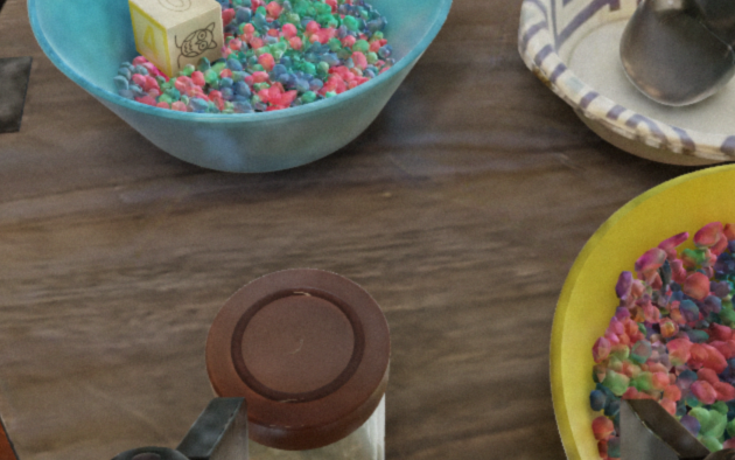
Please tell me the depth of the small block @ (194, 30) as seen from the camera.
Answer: 397 mm
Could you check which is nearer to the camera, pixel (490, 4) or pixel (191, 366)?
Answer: pixel (191, 366)
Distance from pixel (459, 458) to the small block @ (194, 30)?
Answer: 216 mm
